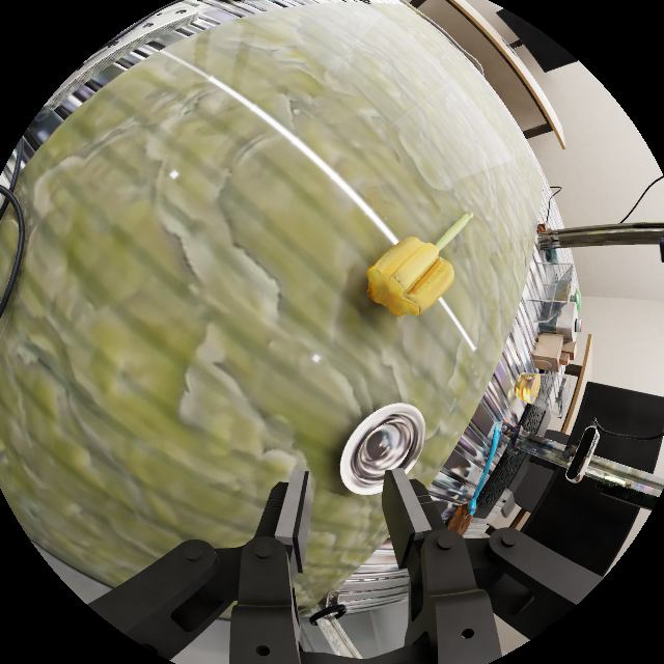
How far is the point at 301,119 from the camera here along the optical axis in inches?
6.82

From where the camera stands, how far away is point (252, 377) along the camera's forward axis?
18.2 cm

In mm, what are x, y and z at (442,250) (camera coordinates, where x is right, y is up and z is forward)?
(124, 91, 255)

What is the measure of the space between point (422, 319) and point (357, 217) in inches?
4.74

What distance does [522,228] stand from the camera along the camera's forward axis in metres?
0.354

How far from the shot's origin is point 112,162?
0.367ft

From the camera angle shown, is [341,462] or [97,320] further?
[341,462]

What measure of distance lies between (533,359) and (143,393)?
0.614 metres

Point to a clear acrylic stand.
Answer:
(553,296)

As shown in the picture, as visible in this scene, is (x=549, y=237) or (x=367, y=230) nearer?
(x=367, y=230)

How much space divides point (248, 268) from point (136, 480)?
0.671ft

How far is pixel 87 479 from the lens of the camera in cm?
11.9

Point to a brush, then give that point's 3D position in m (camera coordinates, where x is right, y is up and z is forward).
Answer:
(461, 523), at (0.232, -0.344, 0.320)

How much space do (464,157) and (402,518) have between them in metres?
0.412

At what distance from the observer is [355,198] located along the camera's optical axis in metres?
0.204

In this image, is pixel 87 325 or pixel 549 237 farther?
pixel 549 237

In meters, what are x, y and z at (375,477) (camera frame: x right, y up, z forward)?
(0.043, -0.147, 0.224)

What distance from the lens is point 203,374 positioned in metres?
0.166

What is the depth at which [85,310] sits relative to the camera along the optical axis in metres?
0.121
